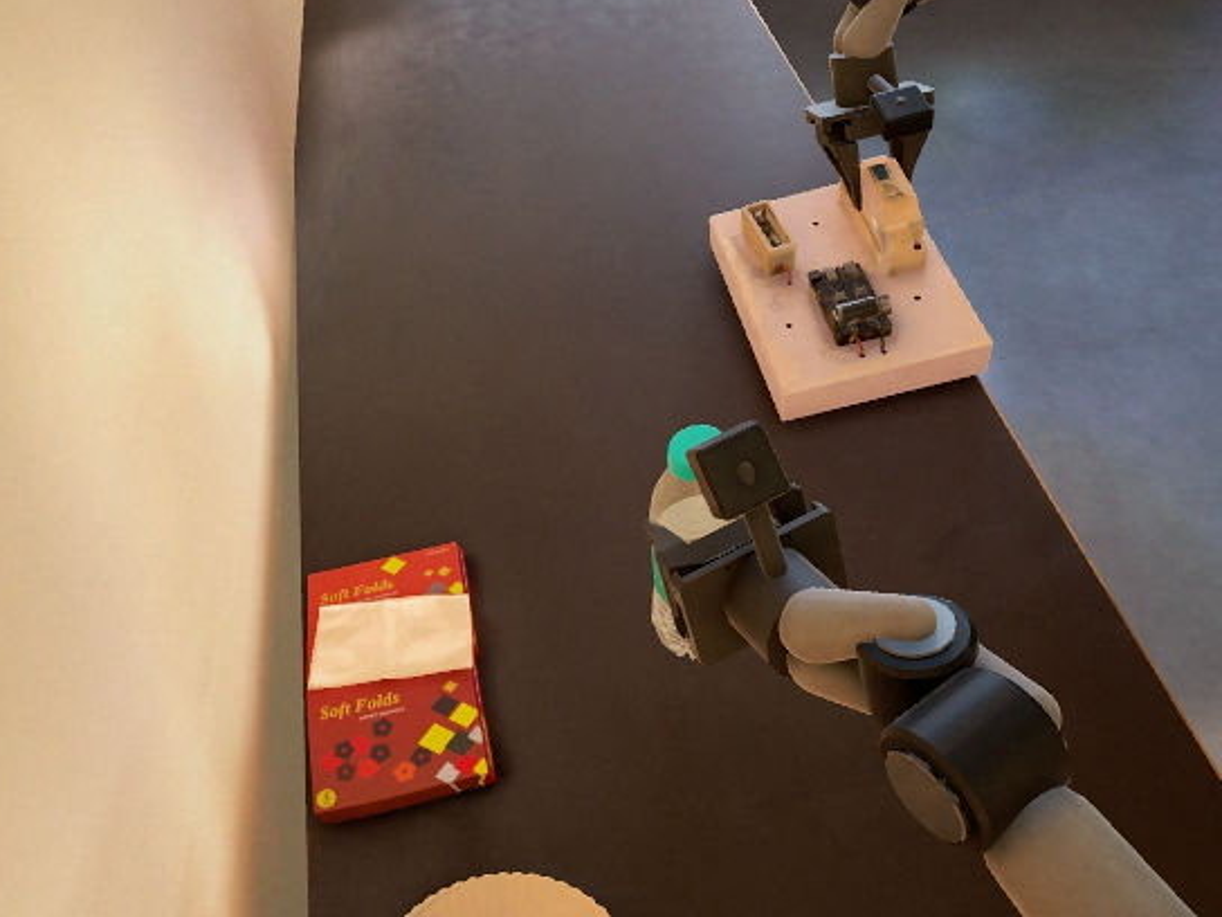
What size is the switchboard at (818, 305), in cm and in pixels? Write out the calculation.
True span: about 19.6 cm
Edge pixels: (748, 334), (941, 257)
Span in pixels = sqrt((941 - 748)^2 + (334 - 257)^2) = 208 px
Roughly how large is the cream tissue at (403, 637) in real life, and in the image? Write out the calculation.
True span: about 13.0 cm
Edge pixels: (314, 648), (471, 629)
Span in pixels = sqrt((471 - 314)^2 + (648 - 629)^2) = 158 px
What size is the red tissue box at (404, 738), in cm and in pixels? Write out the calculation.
True span: about 13.7 cm
Edge pixels: (310, 757), (486, 723)
Span in pixels = sqrt((486 - 310)^2 + (757 - 723)^2) = 179 px
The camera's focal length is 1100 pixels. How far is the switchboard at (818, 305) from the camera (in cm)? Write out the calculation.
Distance from the camera = focal length * true span / span in pixels = 1100 * 19.6 / 208 = 103.7 cm
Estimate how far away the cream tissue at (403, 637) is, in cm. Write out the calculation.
Distance from the camera = focal length * true span / span in pixels = 1100 * 13.0 / 158 = 90.5 cm
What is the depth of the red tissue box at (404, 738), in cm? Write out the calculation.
Distance from the camera = focal length * true span / span in pixels = 1100 * 13.7 / 179 = 84.2 cm
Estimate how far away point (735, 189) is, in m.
1.234
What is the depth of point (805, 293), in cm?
104.5
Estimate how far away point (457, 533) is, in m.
0.989
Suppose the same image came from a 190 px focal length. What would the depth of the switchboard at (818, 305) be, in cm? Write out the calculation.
Distance from the camera = focal length * true span / span in pixels = 190 * 19.6 / 208 = 17.9 cm
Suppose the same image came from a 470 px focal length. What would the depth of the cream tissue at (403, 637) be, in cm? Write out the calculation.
Distance from the camera = focal length * true span / span in pixels = 470 * 13.0 / 158 = 38.7 cm
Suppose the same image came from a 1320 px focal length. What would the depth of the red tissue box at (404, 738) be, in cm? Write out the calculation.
Distance from the camera = focal length * true span / span in pixels = 1320 * 13.7 / 179 = 101.0 cm
